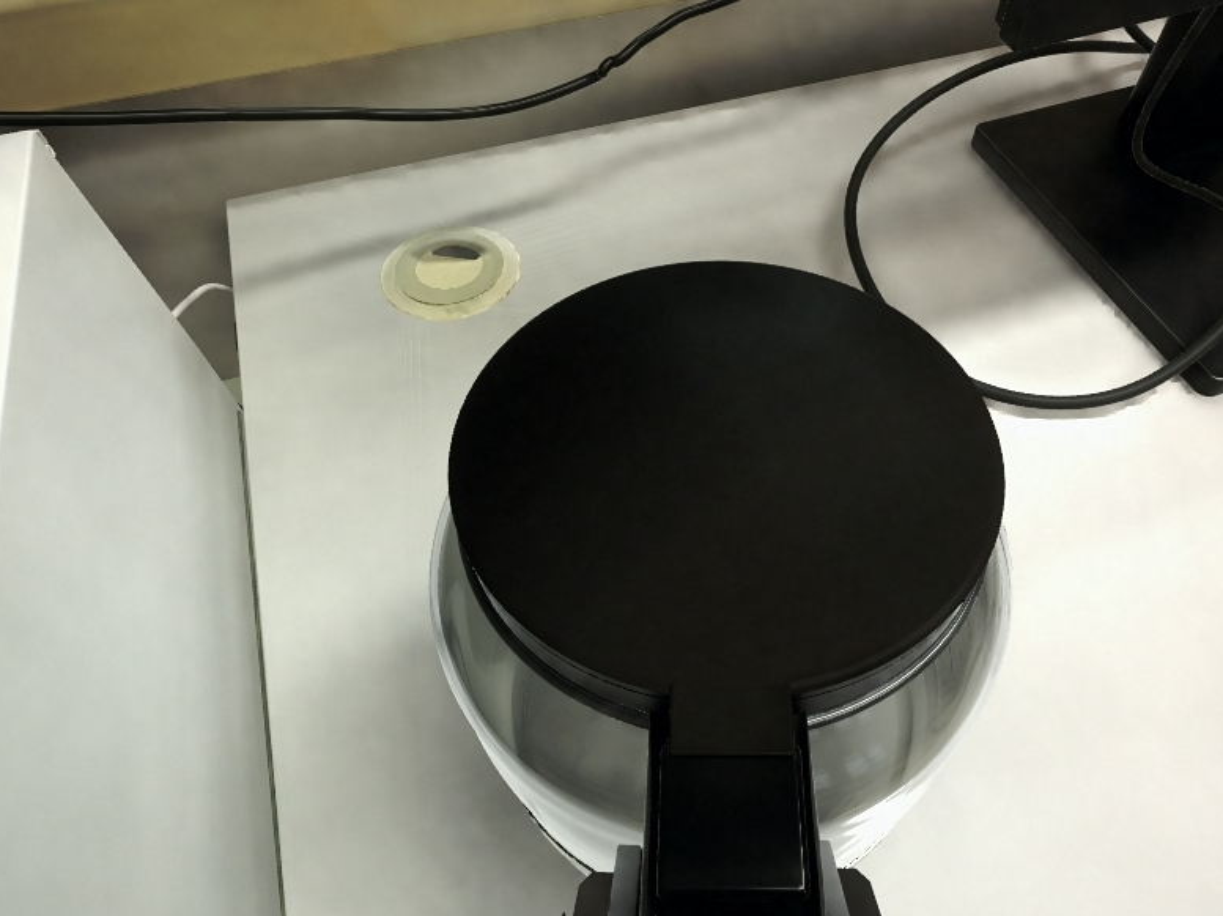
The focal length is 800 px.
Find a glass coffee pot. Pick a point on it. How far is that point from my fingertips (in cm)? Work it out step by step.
Where the fingertips would meet: pixel (723, 879), depth ≈ 17.1 cm
Glass coffee pot: pixel (795, 531), depth ≈ 15.7 cm
Ahead = object depth − fingertip depth = 15.7 − 17.1 = -1.4 cm
Right of the fingertips ≈ 1.4 cm
Down from the fingertips ≈ -7.5 cm
Straight-line distance = √(ahead² + right² + down²) = √((-1.4)² + 1.4² + (-7.5)²) = 7.8 cm
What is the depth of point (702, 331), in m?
0.19
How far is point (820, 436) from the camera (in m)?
0.17
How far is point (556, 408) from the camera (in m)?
0.17
